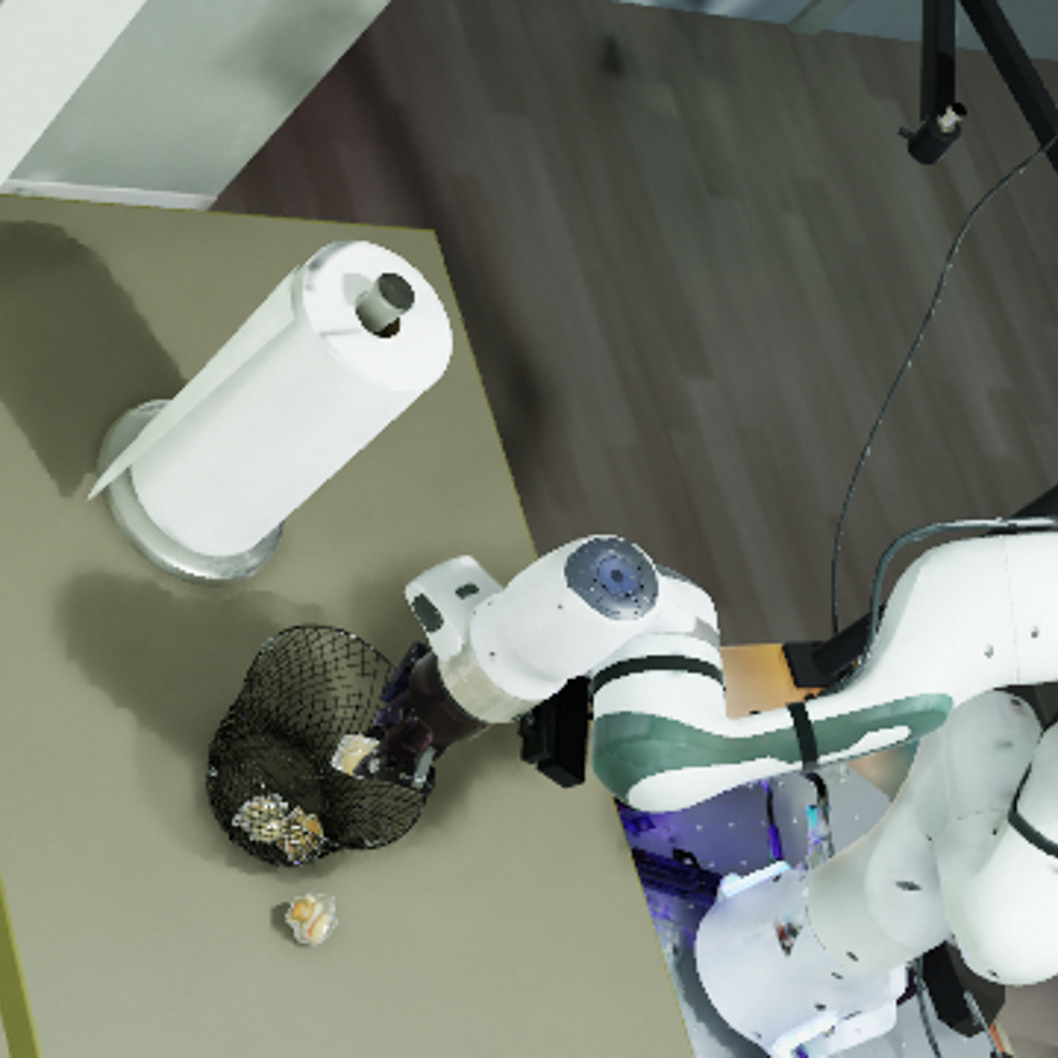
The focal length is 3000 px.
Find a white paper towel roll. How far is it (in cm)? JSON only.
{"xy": [248, 456], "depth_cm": 244.5}
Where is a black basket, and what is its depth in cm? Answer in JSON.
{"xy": [251, 674], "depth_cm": 245.1}
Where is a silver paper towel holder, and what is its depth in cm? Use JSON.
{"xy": [145, 530], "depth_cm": 254.4}
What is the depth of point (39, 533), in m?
2.505
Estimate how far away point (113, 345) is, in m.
2.645
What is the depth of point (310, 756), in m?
2.535
